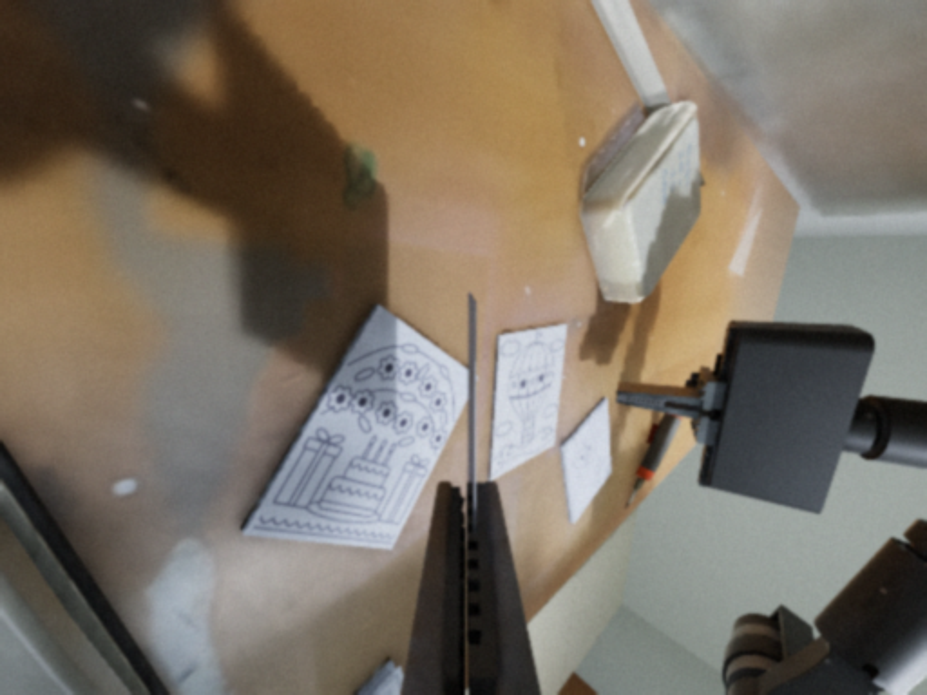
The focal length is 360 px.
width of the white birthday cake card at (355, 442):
122 mm.
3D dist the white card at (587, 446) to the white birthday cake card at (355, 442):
289 mm.
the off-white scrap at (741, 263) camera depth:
765 mm.
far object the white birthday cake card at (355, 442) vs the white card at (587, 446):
The white card.
